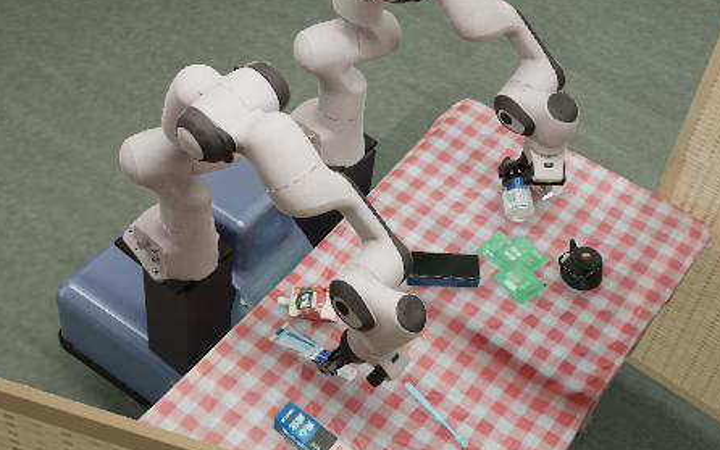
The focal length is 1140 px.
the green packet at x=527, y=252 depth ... 2.64 m
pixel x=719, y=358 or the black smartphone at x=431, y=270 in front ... the black smartphone at x=431, y=270
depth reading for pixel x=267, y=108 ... 1.98 m
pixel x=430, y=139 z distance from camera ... 2.87 m
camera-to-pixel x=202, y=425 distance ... 2.27 m
